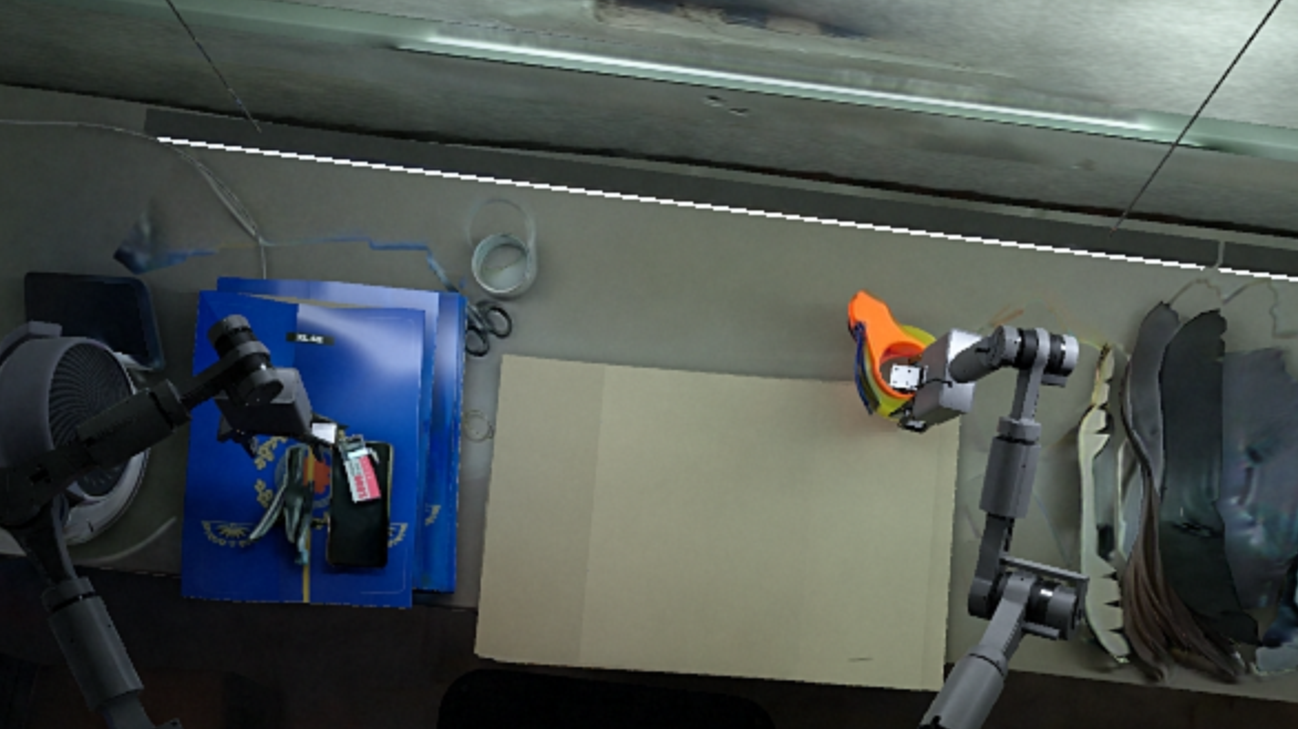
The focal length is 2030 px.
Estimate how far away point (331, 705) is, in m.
3.376
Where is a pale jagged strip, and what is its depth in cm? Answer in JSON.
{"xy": [1088, 559], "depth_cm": 265.7}
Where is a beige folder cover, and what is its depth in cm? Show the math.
Position in the image: (745, 468)
Edge pixels: (489, 504), (930, 542)
Span in pixels = √((930 - 489)² + (542 - 504)²) = 443 px
Actual span ≈ 58.1 cm
Depth = focal length × actual span / span in pixels = 2030 × 58.1 / 443 = 266.2 cm
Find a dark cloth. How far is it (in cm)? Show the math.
Position in the image: (1270, 539)
Edge pixels: (1254, 608), (1270, 347)
Span in pixels = √((1270 - 1254)² + (608 - 347)²) = 261 px
Actual span ≈ 35.3 cm
Depth = focal length × actual span / span in pixels = 2030 × 35.3 / 261 = 274.6 cm
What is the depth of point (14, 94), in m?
2.682
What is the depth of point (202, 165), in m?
2.683
